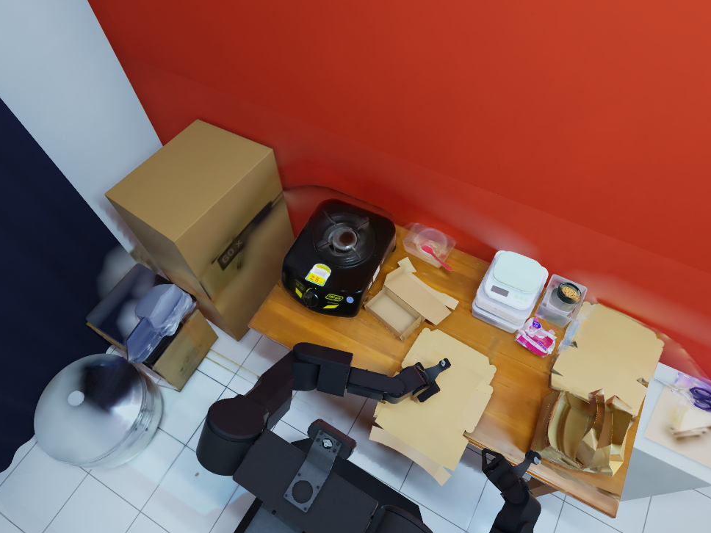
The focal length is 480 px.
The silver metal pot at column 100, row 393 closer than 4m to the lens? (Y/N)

Y.

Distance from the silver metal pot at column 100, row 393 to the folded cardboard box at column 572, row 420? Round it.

Roughly 1.8m.

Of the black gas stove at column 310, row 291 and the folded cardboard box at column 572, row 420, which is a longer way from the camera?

The black gas stove.

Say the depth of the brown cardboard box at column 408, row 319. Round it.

Roughly 1.6m.

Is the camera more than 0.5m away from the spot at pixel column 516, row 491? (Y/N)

Y.

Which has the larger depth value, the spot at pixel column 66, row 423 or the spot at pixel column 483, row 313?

The spot at pixel column 66, row 423.

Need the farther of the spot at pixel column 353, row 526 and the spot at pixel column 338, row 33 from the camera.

The spot at pixel column 338, row 33.

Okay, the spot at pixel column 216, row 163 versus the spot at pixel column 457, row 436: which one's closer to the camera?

The spot at pixel column 457, row 436.

